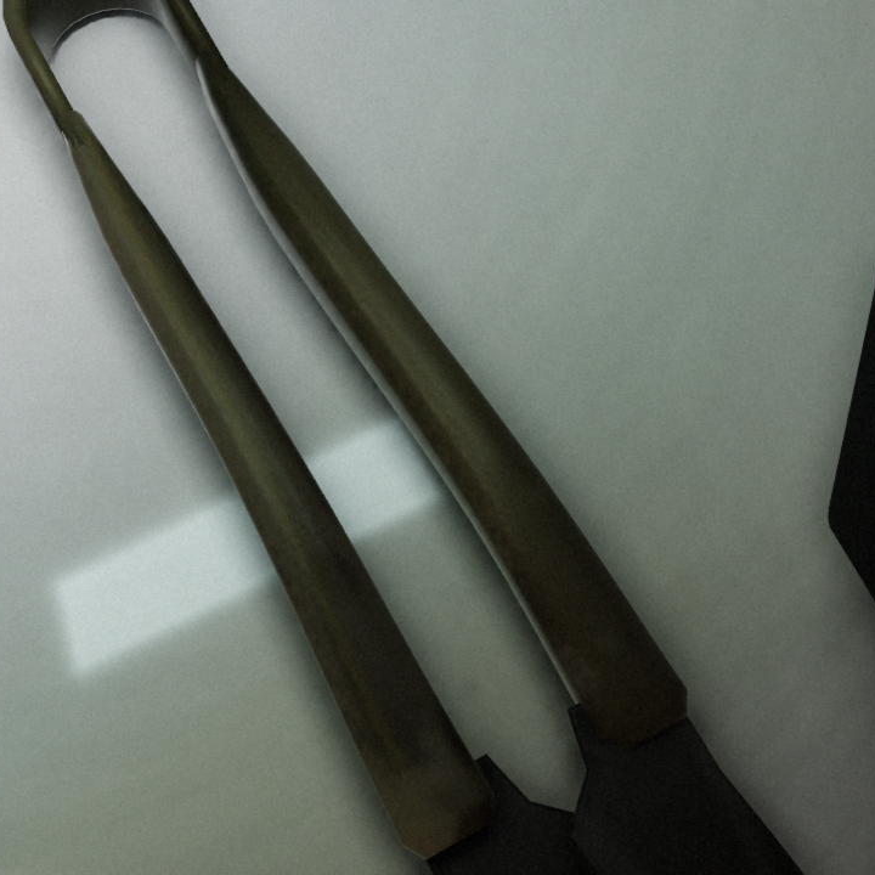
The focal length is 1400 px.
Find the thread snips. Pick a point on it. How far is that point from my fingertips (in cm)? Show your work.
Where the fingertips would meet: pixel (321, 377), depth ≈ 8.6 cm
Thread snips: pixel (625, 727), depth ≈ 9.0 cm
Forward = object depth - fingertip depth = 9.0 - 8.6 = 0.4 cm
Right of the fingertips ≈ 2.0 cm
Down from the fingertips ≈ 2.2 cm
Straight-line distance = sqrt(forward^2 + right^2 + down^2) = sqrt(0.4^2 + 2.0^2 + 2.2^2) = 3.0 cm
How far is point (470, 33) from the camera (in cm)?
11.6
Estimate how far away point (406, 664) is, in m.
0.091
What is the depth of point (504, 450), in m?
0.095
